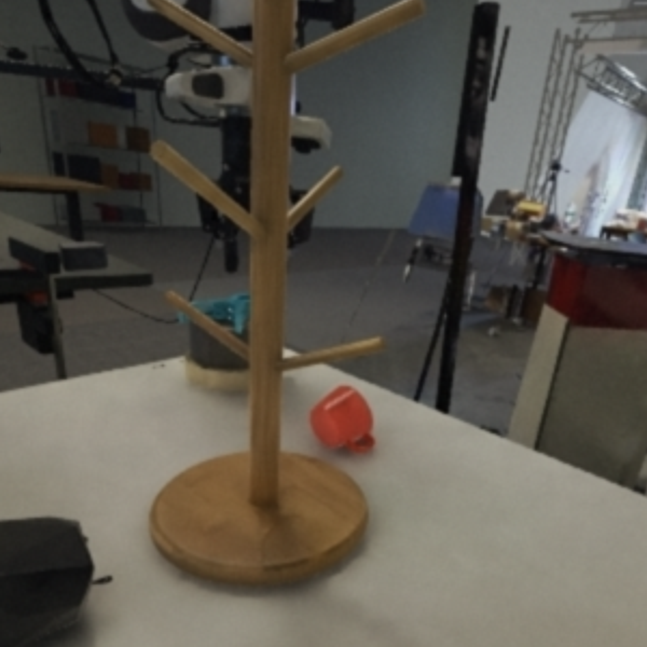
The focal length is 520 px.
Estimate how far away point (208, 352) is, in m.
0.615
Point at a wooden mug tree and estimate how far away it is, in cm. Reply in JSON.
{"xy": [268, 492], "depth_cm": 40.1}
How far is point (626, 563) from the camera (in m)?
0.418
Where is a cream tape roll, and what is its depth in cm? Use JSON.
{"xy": [240, 376], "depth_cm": 62.3}
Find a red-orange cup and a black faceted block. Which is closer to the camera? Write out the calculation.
Red-orange cup: pixel (346, 404), depth ≈ 51.6 cm
Black faceted block: pixel (54, 563), depth ≈ 28.1 cm
Comparison: 28.1 < 51.6
Closer: black faceted block
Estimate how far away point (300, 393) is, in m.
0.647
